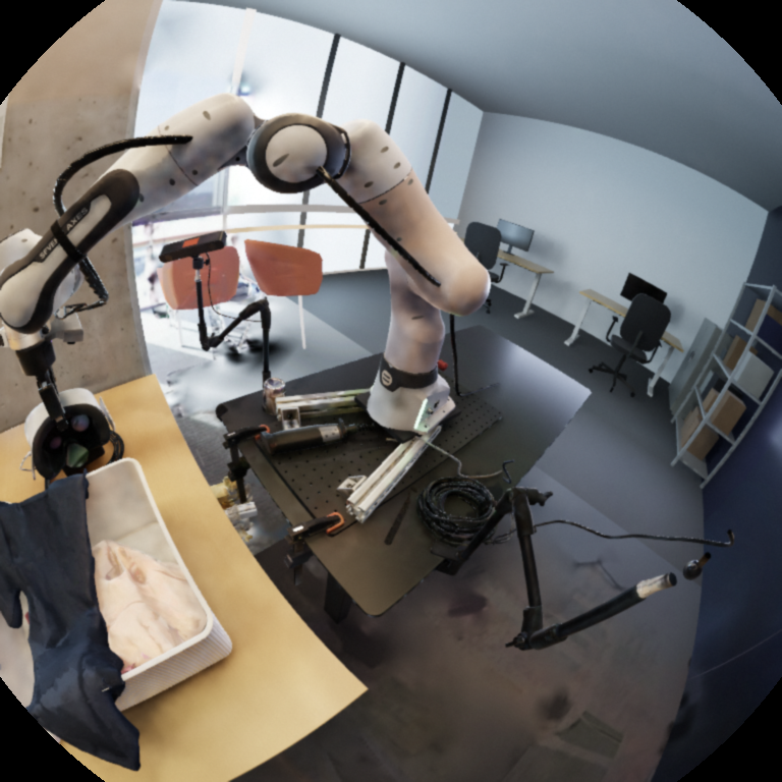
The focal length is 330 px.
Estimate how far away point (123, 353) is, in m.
0.684
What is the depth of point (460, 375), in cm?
107.7
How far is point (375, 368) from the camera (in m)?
1.012
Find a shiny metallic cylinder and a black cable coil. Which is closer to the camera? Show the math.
Shiny metallic cylinder: pixel (273, 387), depth: about 73.2 cm
Black cable coil: pixel (483, 508), depth: about 61.3 cm
Compare the depths: 61.3 < 73.2
Answer: black cable coil
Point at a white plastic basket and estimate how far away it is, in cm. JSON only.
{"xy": [112, 486], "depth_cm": 36.7}
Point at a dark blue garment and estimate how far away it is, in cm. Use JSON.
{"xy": [65, 565], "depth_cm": 24.6}
